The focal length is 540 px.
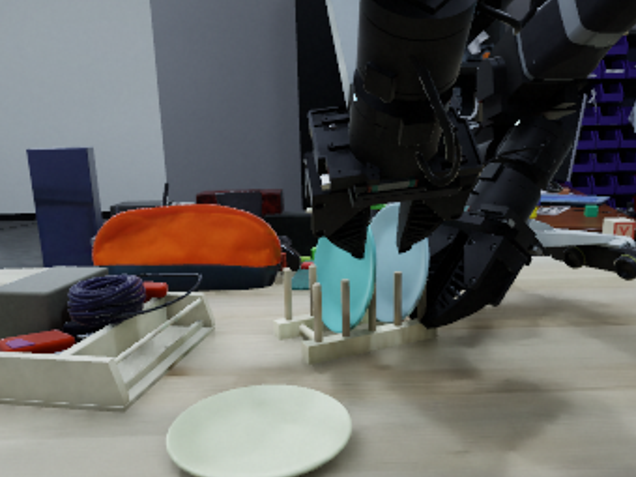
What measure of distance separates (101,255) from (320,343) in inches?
14.37

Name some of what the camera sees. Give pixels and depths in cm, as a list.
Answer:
- wooden box (135,361): 45.6 cm
- dark coiled cord (85,292): 44.7 cm
- wooden dish rack (395,333): 48.0 cm
- pale plate (264,451): 32.0 cm

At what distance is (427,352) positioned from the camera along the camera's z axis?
1.537ft

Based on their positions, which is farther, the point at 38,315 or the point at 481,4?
the point at 38,315

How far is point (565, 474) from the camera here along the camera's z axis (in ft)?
0.958

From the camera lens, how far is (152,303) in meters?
0.514

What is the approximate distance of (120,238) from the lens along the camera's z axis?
26.98 inches

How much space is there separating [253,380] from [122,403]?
97 millimetres

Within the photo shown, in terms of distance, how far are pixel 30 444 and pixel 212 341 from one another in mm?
190

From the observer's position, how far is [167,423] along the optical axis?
363mm

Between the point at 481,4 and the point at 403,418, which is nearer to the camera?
the point at 481,4

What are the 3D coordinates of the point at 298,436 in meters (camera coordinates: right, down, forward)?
(-0.012, 0.125, 0.336)

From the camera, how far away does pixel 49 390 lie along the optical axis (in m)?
0.388

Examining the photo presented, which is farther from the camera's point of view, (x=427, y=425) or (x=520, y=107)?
(x=520, y=107)

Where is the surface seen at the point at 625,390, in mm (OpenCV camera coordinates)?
(226, 112, 388)

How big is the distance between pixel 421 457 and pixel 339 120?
216mm

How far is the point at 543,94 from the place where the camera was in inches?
19.93

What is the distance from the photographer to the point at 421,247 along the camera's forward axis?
48.0cm
